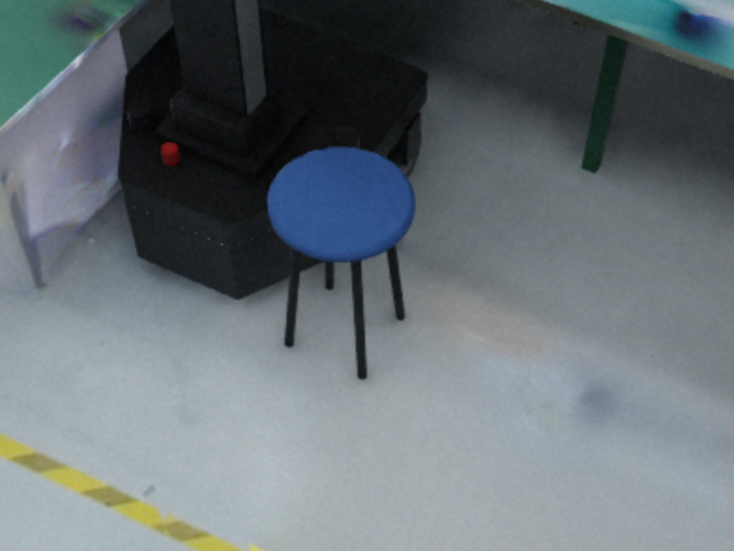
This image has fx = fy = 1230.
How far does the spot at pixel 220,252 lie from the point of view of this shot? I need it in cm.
259
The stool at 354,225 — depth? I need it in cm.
231
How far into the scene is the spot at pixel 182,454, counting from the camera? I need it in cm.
250
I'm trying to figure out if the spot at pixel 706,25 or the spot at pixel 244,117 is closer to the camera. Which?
spot at pixel 706,25
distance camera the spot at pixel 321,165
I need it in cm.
240
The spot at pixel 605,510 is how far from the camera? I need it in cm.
241
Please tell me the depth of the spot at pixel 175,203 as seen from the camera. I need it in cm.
254
